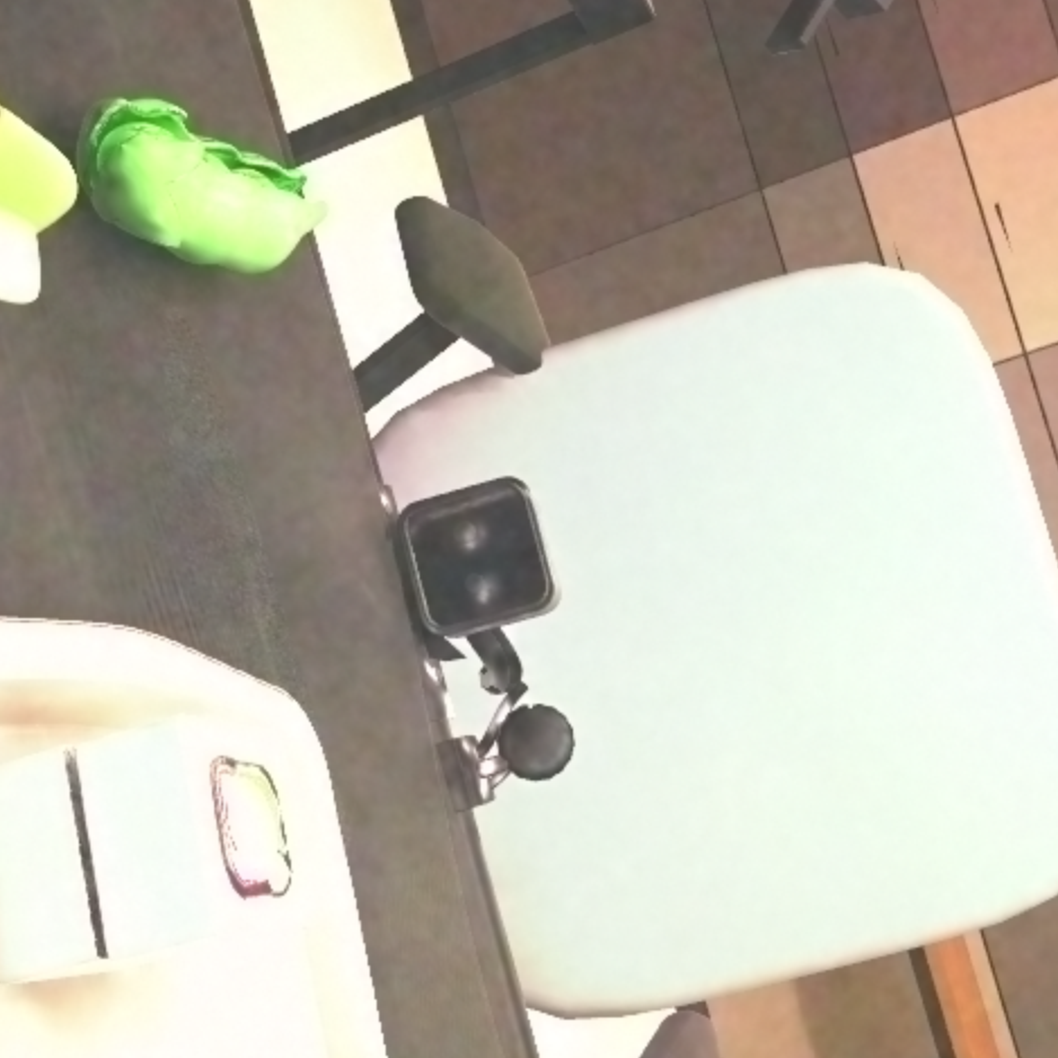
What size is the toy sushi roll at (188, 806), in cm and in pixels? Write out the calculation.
Real size ~ 4.2 cm
Edge pixels: (172, 717), (215, 951)
Apparent size = sqrt((215 - 172)**2 + (951 - 717)**2) = 238 px
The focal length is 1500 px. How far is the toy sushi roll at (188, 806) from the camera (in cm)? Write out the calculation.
Depth = focal length * real size / apparent size = 1500 * 4.2 / 238 = 26.5 cm
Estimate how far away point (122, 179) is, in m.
0.349
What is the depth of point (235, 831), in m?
0.252
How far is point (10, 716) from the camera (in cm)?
27.2
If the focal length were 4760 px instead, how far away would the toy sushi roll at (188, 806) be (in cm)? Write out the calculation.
Depth = focal length * real size / apparent size = 4760 * 4.2 / 238 = 84.0 cm
